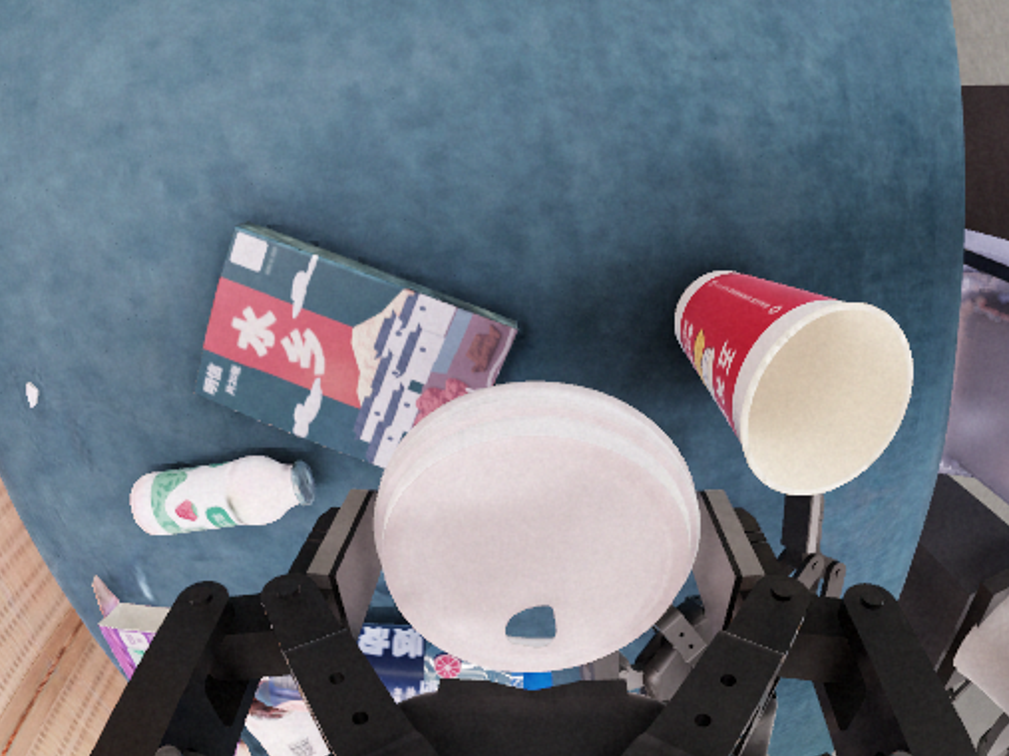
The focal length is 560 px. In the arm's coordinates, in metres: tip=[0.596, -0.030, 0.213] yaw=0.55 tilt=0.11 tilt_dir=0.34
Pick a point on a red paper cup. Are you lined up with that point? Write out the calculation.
Red paper cup: at (852, 382)
Going straight down, the gripper lands at: (510, 347)
Error right in the picture ≈ 0.148 m
Error up in the picture ≈ 0.002 m
Picture right, in the arm's axes = (cos(yaw), sin(yaw)) = (cos(0.55), sin(0.55)) = (0.853, 0.523)
Picture up, in the arm's axes = (-sin(yaw), cos(yaw)) = (-0.523, 0.853)
Move = error right × picture right + error up × picture up = 0.148 × (0.853, 0.523) + 0.002 × (-0.523, 0.853) = (0.125, 0.079) m
New position = tip + move = (0.596, -0.030) + (0.125, 0.079) = (0.721, 0.049) m
Distance to move = √(0.125² + 0.079²) = 0.148 m
Lined up (within 0.02 m)? 0.148 ≥ 0.02, so no
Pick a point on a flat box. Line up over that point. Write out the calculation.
Flat box: at (287, 343)
Going straight down, the gripper lands at: (510, 347)
Error right in the picture ≈ -0.111 m
Error up in the picture ≈ 0.007 m
Picture right, in the arm's axes = (cos(yaw), sin(yaw)) = (cos(0.55), sin(0.55)) = (0.853, 0.523)
Picture up, in the arm's axes = (-sin(yaw), cos(yaw)) = (-0.523, 0.853)
Move = error right × picture right + error up × picture up = -0.111 × (0.853, 0.523) + 0.007 × (-0.523, 0.853) = (-0.098, -0.052) m
New position = tip + move = (0.596, -0.030) + (-0.098, -0.052) = (0.498, -0.082) m
Distance to move = √((-0.098)² + (-0.052)²) = 0.111 m
Lined up already (within 0.02 m)? 0.111 ≥ 0.02, so no
